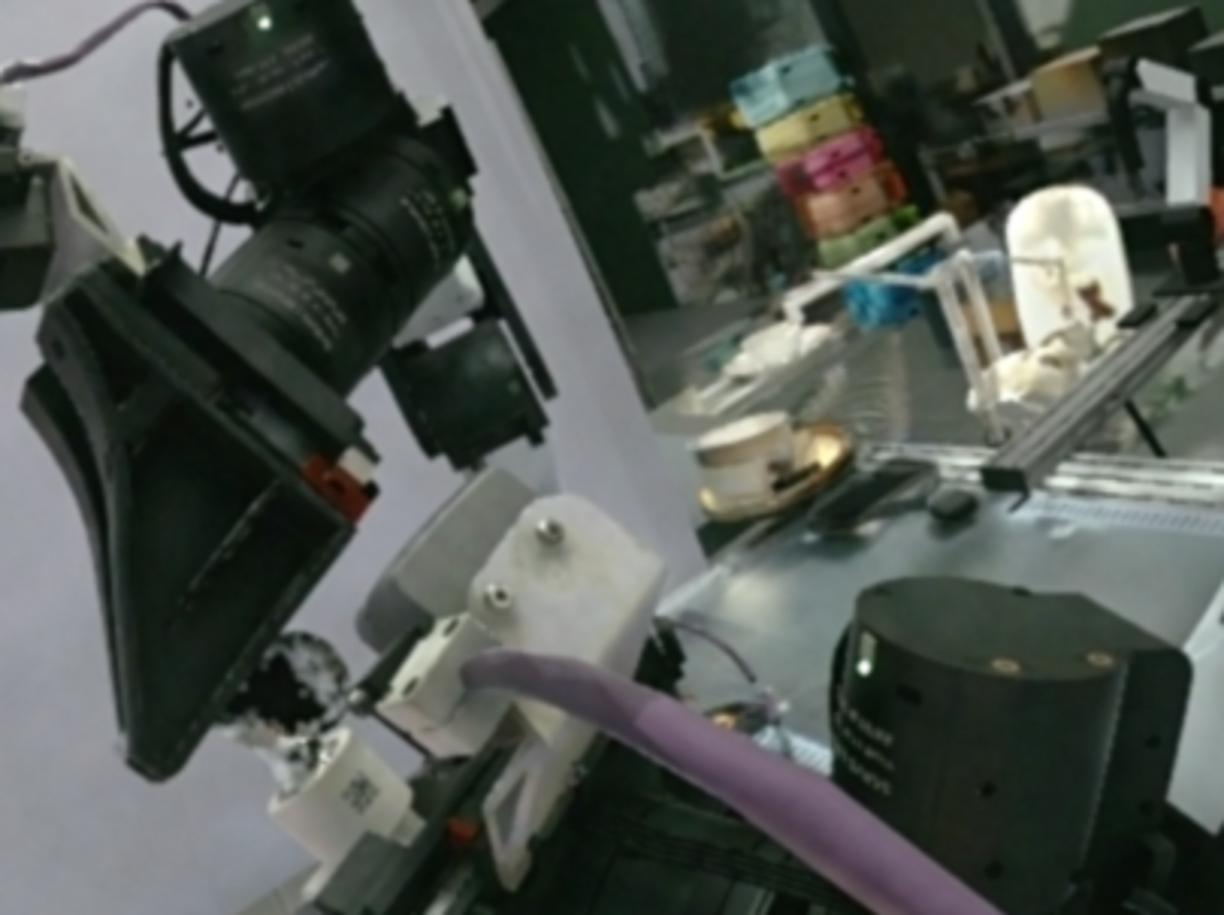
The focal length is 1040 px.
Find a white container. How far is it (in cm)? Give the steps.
Position in the image: (729, 466)
Edge pixels: (698, 476), (794, 444)
Size in the image = √((794 − 698)² + (476 − 444)²) = 101 px
True size ≈ 12.2 cm
Depth = focal length × true size ÷ size in the image = 1040 × 12.2 ÷ 101 = 125.6 cm
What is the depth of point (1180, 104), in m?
1.163
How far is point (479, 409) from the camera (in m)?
0.613
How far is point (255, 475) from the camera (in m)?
0.255
